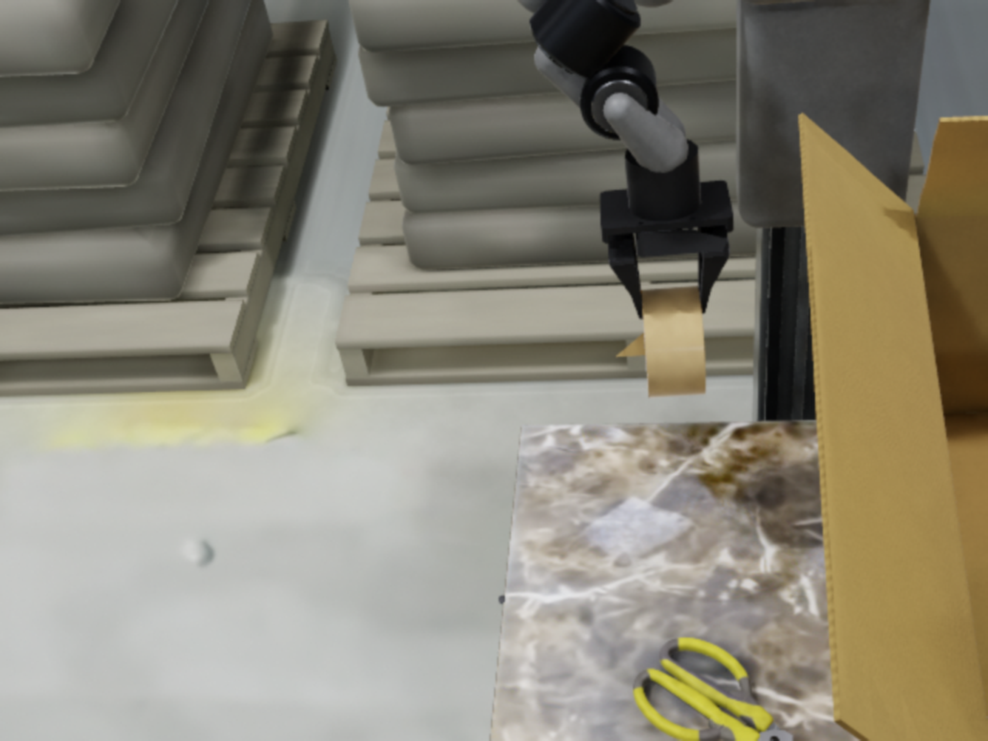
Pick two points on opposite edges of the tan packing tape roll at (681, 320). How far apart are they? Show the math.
Physical size ≈ 8.9 cm
Edges: (656, 288), (663, 396)
Size in pixels = √((663 - 656)² + (396 - 288)²) = 108 px
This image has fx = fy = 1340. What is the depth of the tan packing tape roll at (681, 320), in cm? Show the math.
Depth = focal length × physical size / size in pixels = 1340 × 8.9 / 108 = 110.4 cm
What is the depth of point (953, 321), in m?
1.222
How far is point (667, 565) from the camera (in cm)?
123.3
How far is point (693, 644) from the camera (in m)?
1.158
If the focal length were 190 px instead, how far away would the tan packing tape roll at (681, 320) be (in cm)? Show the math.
Depth = focal length × physical size / size in pixels = 190 × 8.9 / 108 = 15.7 cm
